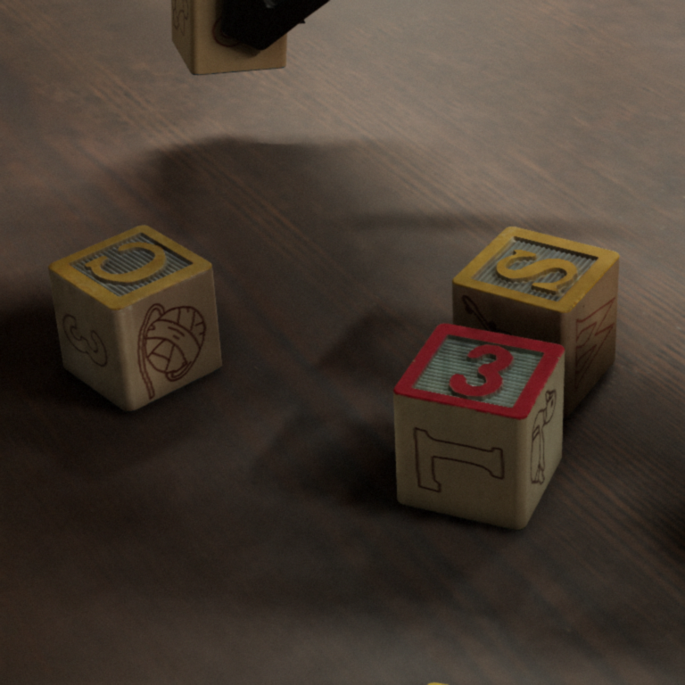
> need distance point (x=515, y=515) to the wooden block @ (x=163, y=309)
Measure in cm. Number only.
10.0
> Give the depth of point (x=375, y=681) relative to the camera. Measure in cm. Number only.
33.8
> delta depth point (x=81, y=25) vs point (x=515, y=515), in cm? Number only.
25.3
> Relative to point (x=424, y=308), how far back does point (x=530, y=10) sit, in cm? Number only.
16.3
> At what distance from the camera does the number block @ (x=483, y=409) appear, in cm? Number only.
36.0
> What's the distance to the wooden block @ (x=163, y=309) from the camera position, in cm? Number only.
41.1
